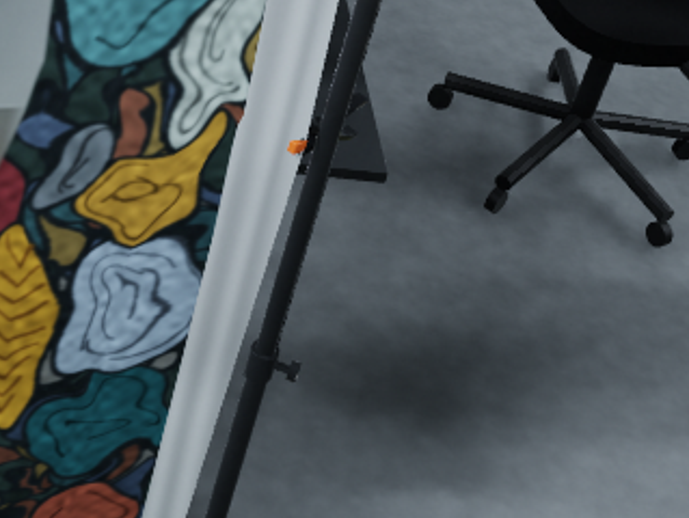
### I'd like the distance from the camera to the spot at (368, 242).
around 11 ft

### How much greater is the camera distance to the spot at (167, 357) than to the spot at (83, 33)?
around 1 ft

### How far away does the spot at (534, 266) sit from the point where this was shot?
around 11 ft

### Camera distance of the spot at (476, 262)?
around 11 ft

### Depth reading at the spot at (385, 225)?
around 11 ft

